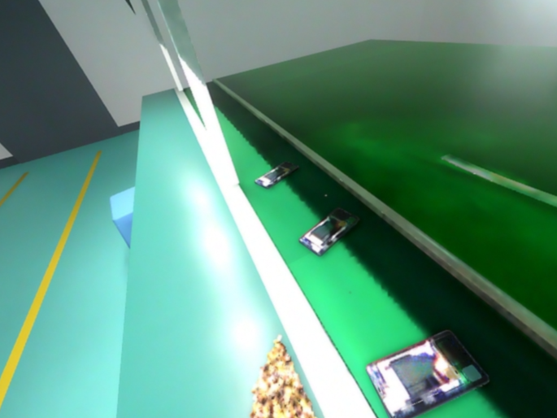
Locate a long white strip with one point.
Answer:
(306, 330)

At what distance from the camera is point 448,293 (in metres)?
0.459

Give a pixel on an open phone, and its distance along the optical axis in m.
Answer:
[335,227], 0.630 m

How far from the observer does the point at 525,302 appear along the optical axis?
40.9cm

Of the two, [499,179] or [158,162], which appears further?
[158,162]

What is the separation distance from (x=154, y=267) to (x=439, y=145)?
100.6 cm

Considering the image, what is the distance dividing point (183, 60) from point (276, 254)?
52.6cm

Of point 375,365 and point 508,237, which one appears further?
point 508,237

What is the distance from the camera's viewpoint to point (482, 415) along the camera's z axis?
0.329m

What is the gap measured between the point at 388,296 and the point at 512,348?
197 mm

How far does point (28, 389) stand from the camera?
46.84 inches

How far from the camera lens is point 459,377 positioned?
0.356 m

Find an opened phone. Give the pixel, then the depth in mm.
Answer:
(396, 382), 367 mm

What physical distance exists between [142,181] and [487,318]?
3.691 feet

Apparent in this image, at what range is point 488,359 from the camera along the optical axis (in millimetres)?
373

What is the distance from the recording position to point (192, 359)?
43.5 centimetres

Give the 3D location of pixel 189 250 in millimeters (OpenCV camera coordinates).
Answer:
(-235, 111, 637)

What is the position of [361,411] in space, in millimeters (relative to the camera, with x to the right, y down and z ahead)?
(119, 290, 338)

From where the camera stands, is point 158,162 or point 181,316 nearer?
point 181,316

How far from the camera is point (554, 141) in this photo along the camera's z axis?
0.734 metres
